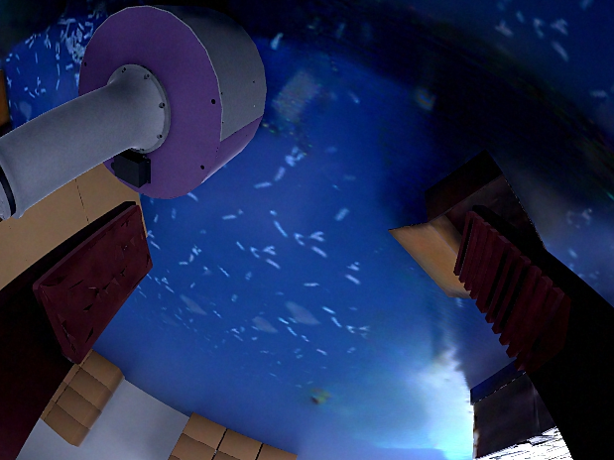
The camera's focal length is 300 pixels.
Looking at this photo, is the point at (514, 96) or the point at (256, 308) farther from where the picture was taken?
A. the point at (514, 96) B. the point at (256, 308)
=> B.
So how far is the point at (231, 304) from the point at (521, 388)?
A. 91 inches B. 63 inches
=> B.
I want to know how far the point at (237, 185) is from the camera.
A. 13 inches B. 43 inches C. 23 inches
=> B.
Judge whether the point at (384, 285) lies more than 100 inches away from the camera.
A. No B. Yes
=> A.
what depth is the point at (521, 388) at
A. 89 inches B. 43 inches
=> B.
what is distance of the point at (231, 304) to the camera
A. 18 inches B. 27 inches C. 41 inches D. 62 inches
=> D.
